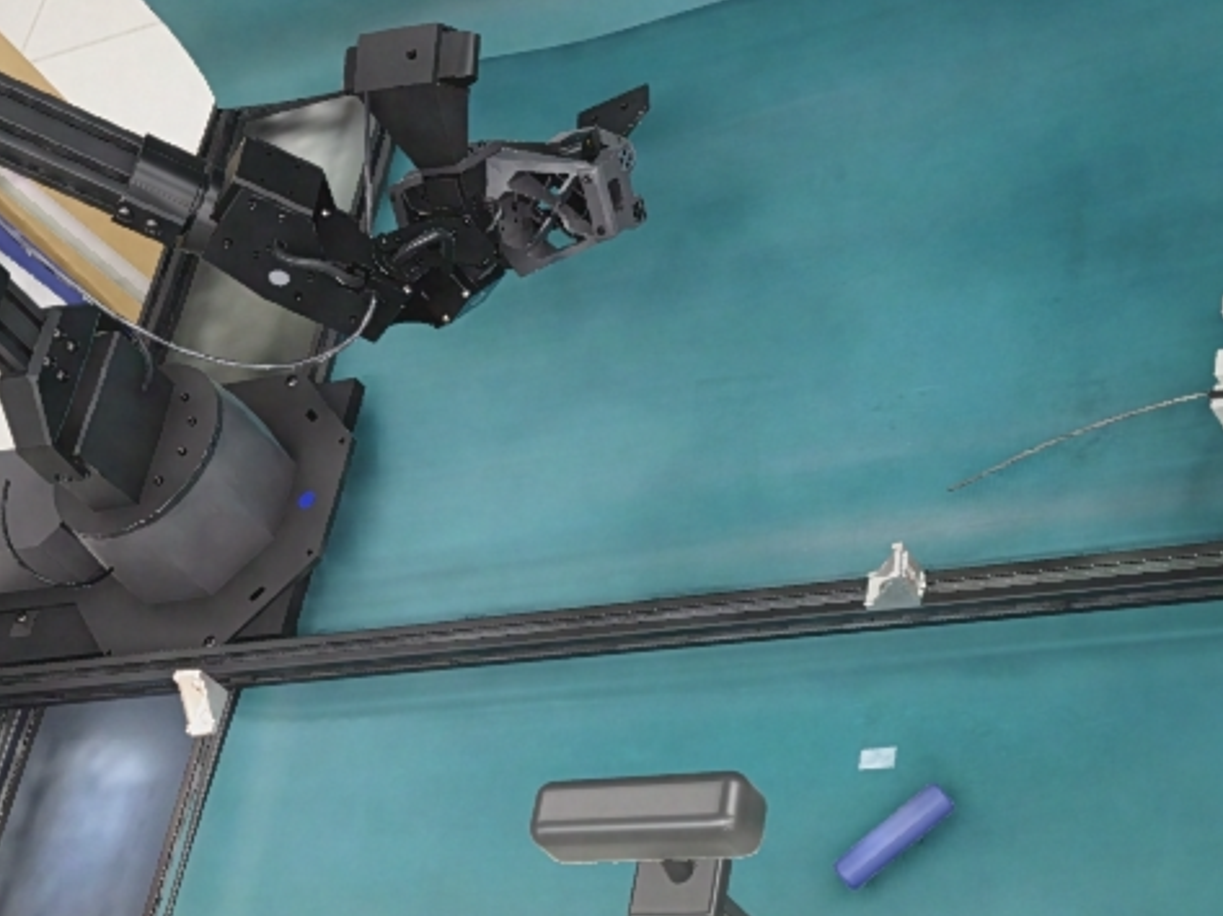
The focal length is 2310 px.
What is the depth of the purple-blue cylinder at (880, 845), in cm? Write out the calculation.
Real span ≈ 6.2 cm
Opposite edges: (840, 879), (945, 793)
Span in the image = √((945 - 840)² + (879 - 793)²) = 136 px
Distance from the camera = focal length × real span / span in the image = 2310 × 6.2 / 136 = 105.3 cm
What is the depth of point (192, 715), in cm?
134.2
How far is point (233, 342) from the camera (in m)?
1.573
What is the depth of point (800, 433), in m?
1.245
